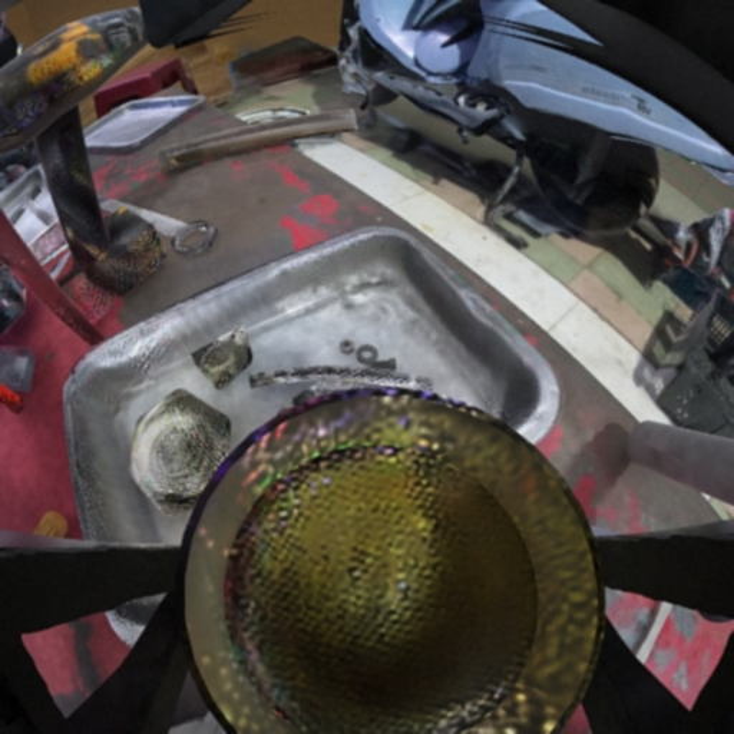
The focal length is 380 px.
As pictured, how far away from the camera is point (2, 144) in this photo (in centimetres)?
13.2

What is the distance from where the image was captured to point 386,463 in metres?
0.091

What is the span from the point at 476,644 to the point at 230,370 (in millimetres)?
219

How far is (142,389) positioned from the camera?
25.2cm

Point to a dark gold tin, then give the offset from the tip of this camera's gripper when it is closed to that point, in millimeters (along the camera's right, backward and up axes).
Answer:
(360, 615), offset (-4, 7, -6)

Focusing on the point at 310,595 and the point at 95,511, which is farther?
the point at 95,511

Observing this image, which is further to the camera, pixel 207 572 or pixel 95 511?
pixel 95 511

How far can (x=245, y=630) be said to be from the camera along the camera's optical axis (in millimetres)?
69

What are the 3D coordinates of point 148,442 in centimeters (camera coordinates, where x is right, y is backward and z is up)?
(-13.6, -20.8, -4.7)

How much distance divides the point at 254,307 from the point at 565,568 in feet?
0.838

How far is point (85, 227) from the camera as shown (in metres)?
0.238

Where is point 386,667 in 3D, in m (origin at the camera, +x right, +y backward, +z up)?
(0.004, -0.065, -0.065)

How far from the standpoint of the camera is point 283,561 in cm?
7.8

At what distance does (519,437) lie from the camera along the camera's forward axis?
6.9 centimetres

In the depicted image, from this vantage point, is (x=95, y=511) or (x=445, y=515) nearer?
(x=445, y=515)

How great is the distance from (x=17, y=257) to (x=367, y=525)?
0.800ft

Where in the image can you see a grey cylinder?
(677, 463)

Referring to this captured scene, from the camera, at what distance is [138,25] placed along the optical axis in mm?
154

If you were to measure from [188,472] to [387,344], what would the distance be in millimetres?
158
